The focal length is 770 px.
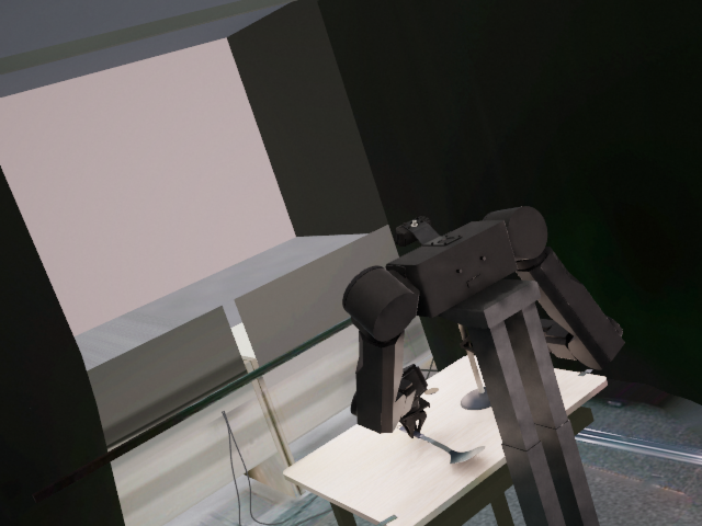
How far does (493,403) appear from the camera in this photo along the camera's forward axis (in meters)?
1.63

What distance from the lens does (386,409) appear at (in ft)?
5.76

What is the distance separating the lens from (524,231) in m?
1.73

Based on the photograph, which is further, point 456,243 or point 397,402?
point 397,402

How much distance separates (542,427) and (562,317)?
0.28 metres

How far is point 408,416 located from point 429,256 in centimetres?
69.4

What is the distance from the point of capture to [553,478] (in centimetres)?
171.7

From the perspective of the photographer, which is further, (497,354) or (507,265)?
(507,265)

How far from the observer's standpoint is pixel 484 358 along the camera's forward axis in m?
1.59

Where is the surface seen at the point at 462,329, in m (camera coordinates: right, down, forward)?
(0.327, 0.195, 2.267)

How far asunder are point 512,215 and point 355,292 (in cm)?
42.1

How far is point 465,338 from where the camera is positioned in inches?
89.52

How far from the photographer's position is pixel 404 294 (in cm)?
151.9

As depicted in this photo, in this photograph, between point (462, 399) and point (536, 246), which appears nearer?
point (536, 246)

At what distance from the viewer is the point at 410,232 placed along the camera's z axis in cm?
171.3

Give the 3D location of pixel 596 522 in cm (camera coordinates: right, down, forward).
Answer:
(54.6, 57.8, 171.7)

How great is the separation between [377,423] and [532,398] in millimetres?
362
